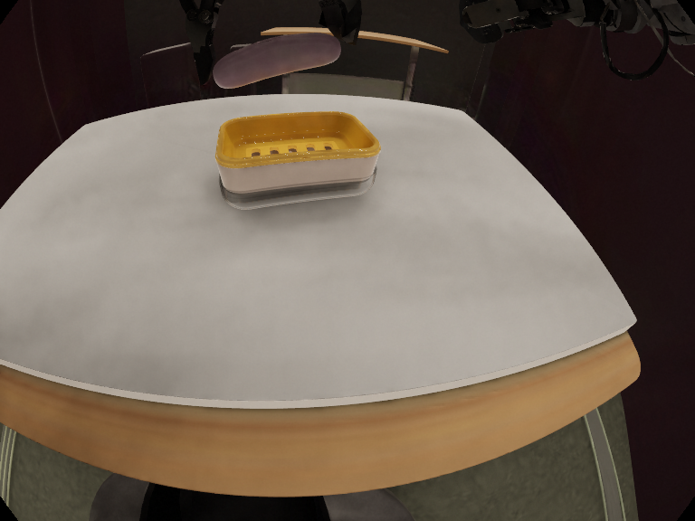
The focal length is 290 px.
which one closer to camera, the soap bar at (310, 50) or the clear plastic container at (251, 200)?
The soap bar
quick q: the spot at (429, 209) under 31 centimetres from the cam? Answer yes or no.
Yes
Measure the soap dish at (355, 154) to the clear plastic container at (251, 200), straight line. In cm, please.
8.5 centimetres
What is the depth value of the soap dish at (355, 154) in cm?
20.6 centimetres
